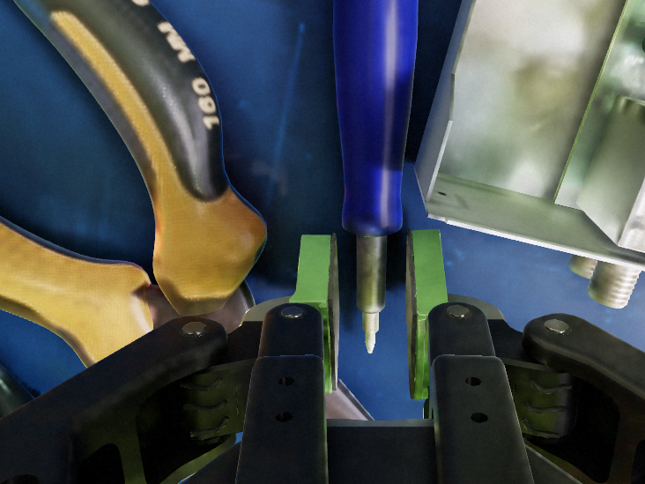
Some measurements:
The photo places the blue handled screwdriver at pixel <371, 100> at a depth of 15.1 centimeters.
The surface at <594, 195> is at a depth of 15.5 centimeters.
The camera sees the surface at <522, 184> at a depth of 17.1 centimeters.
